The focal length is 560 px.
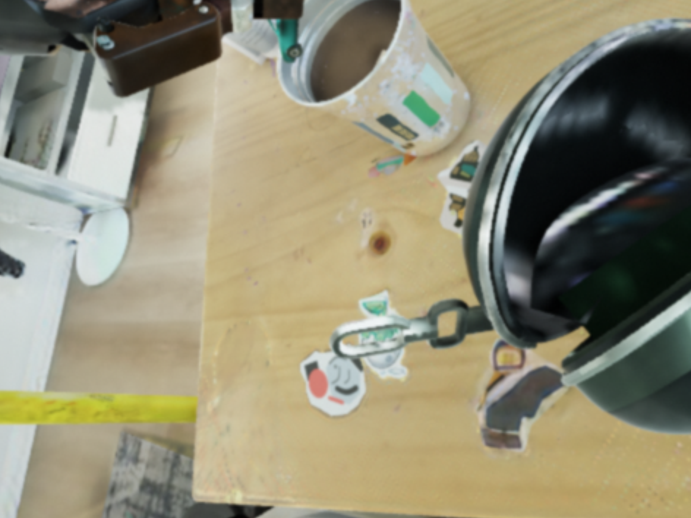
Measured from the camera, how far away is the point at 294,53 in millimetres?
328

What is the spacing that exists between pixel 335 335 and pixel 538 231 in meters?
0.083

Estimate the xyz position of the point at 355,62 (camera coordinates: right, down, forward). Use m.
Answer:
(0.007, -0.148, 0.413)

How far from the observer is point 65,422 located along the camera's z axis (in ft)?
3.869

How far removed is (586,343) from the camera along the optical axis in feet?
0.479

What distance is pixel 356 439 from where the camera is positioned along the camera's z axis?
1.361 feet

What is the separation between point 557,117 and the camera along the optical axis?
0.597ft

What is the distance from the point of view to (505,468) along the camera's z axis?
0.349 m

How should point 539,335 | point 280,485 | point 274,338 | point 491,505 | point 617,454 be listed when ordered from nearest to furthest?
point 539,335, point 617,454, point 491,505, point 280,485, point 274,338

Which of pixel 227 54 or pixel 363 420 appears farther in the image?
pixel 227 54

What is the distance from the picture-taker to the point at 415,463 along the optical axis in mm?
385

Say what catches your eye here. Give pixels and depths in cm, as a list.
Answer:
- silver cup [419, 116]: 37.6 cm
- black case [630, 122]: 20.6 cm

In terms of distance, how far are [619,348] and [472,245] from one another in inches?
1.57

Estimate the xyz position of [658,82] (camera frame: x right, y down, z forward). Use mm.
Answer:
(115, -65, 203)

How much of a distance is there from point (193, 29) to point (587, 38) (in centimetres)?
26.8

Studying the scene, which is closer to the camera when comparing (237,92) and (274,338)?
(274,338)

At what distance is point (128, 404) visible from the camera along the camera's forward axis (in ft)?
4.188

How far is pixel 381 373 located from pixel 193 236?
1.806 meters
